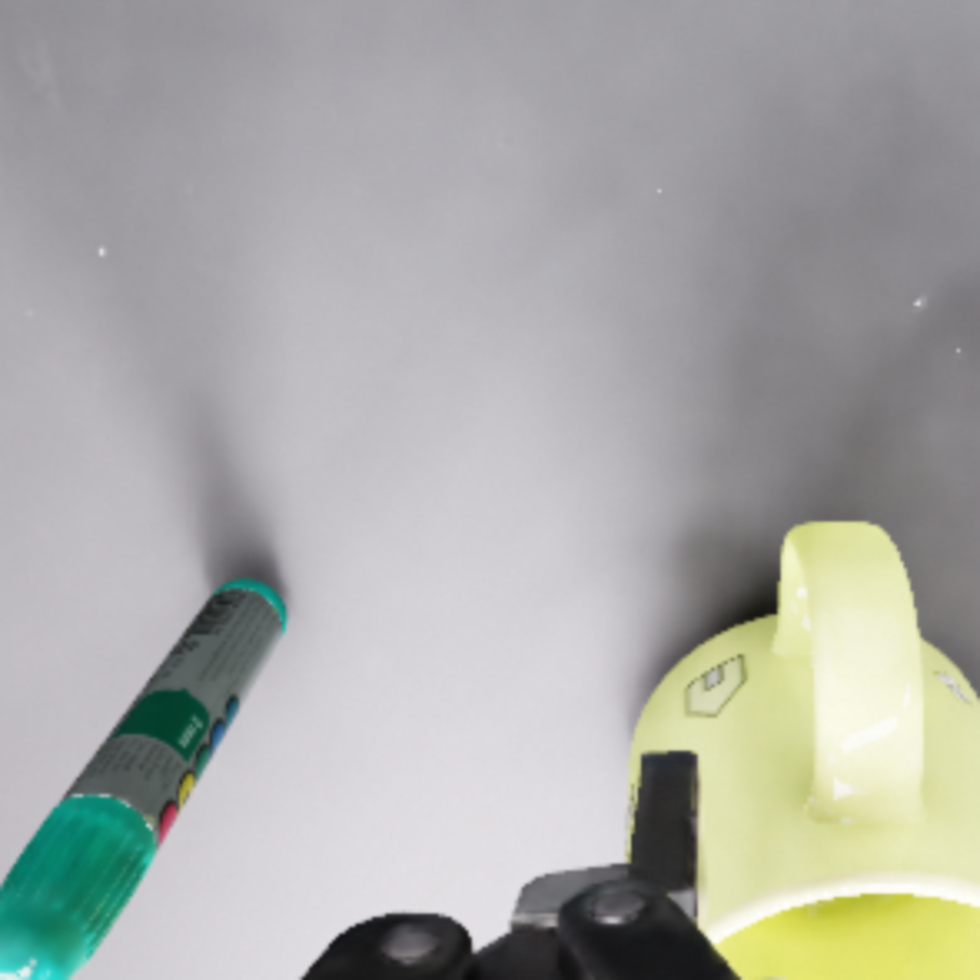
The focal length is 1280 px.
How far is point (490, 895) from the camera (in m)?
0.318
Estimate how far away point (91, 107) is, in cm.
23.7
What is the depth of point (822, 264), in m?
0.249
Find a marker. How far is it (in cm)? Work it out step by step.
Position in the image: (200, 695)
Endpoints: (147, 681), (228, 730)
Size in pixels = √((228 - 147)² + (730 - 681)²) = 95 px
Physical size ≈ 1.7 cm
Depth = focal length · physical size / size in pixels = 1280 · 1.7 / 95 = 22.9 cm
